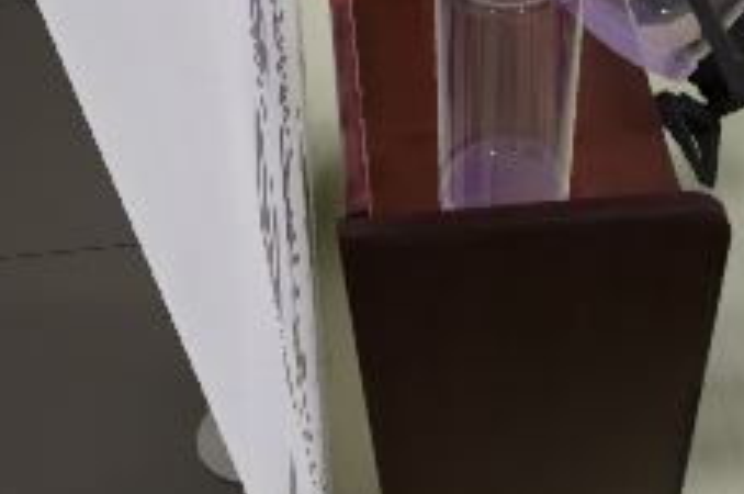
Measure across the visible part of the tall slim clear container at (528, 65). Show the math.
Physical size ≈ 6.9 cm
Edges: (437, 65), (579, 65)
Size in pixels = 579 − 437 = 142 px
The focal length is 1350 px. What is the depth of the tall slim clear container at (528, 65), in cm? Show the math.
Depth = focal length × physical size ÷ size in pixels = 1350 × 6.9 ÷ 142 = 65.6 cm
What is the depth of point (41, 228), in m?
2.135
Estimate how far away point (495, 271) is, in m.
0.661
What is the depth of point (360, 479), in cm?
97.4
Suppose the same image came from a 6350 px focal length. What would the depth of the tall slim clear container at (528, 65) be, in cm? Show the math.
Depth = focal length × physical size ÷ size in pixels = 6350 × 6.9 ÷ 142 = 308.6 cm
